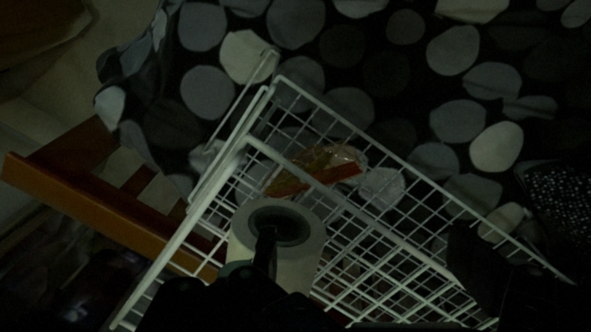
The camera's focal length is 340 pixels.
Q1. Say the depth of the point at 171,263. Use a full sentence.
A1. The camera sees the point at 171,263 at a depth of 0.284 m.

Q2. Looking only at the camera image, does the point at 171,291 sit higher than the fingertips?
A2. No.

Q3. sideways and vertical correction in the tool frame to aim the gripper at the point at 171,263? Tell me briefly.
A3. Move 0.136 m left and 0.079 m down.

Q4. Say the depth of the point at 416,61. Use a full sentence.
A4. The camera sees the point at 416,61 at a depth of 0.523 m.

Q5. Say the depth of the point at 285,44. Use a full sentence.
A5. The camera sees the point at 285,44 at a depth of 0.537 m.

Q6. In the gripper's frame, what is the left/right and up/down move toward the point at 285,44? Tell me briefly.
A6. Move the gripper 0.047 m left and 0.122 m up.

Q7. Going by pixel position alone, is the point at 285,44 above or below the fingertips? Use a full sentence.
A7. The point at 285,44 appears above the fingertips in the image.

